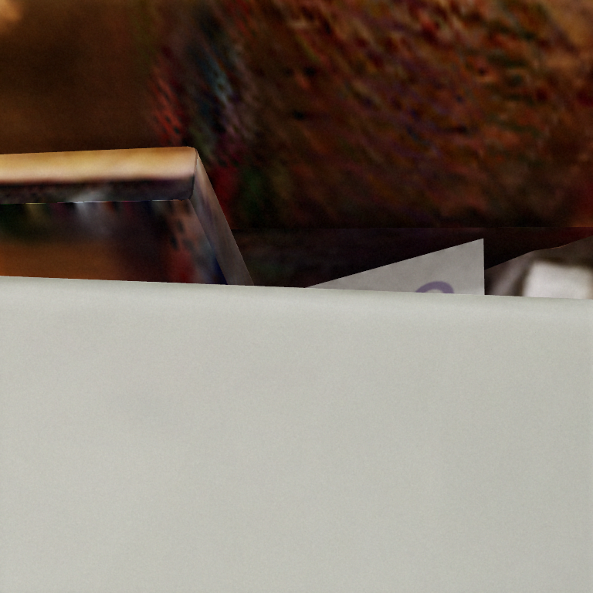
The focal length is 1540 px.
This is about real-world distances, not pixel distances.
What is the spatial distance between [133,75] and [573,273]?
11.3 centimetres

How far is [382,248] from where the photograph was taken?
0.396 m

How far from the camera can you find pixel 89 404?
19.7cm

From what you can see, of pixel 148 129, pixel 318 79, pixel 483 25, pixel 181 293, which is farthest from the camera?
pixel 148 129

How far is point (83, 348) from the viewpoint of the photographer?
203 millimetres

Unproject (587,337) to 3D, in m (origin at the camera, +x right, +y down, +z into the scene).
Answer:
(0.035, 0.005, 0.187)

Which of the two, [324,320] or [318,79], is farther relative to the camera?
[318,79]

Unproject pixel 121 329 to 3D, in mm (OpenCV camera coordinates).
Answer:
(-23, 4, 203)

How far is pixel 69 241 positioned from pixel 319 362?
0.587 feet

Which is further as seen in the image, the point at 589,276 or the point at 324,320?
the point at 589,276

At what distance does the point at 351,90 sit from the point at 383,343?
0.172 metres

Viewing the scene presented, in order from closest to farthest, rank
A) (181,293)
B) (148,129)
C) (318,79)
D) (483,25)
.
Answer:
1. (181,293)
2. (483,25)
3. (318,79)
4. (148,129)

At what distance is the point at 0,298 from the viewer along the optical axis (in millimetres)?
211

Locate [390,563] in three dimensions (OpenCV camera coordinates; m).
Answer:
(0.011, 0.031, 0.176)

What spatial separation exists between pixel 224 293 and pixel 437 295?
28 mm

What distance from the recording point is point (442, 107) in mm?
357

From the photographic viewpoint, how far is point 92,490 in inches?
7.48

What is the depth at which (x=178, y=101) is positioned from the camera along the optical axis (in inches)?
14.55

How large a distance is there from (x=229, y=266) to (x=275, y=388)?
17.9 centimetres

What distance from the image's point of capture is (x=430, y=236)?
395mm

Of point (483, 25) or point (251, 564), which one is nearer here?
point (251, 564)

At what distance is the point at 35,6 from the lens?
0.349m
